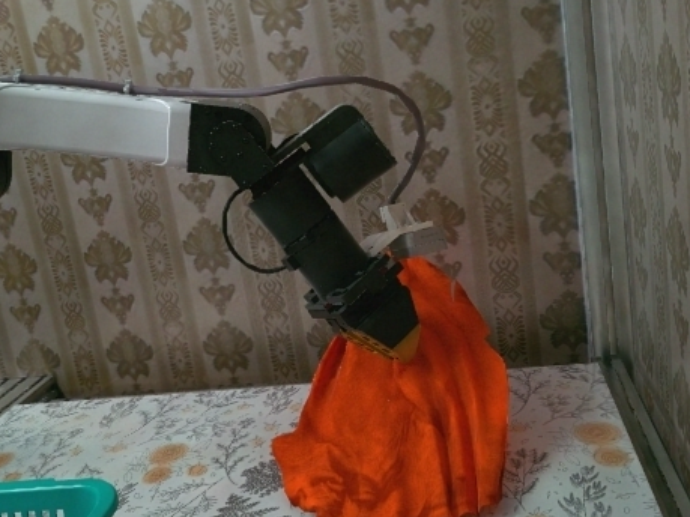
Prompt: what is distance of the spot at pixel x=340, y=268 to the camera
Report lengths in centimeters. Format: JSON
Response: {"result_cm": 64.5}

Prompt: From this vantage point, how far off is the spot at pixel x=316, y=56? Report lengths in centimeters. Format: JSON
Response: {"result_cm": 85.1}

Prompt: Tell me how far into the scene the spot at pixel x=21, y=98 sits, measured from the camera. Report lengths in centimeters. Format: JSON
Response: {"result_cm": 60.3}

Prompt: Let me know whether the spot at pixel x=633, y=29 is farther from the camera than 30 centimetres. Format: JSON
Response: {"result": true}

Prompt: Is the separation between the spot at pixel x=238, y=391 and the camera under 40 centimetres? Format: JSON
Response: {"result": false}

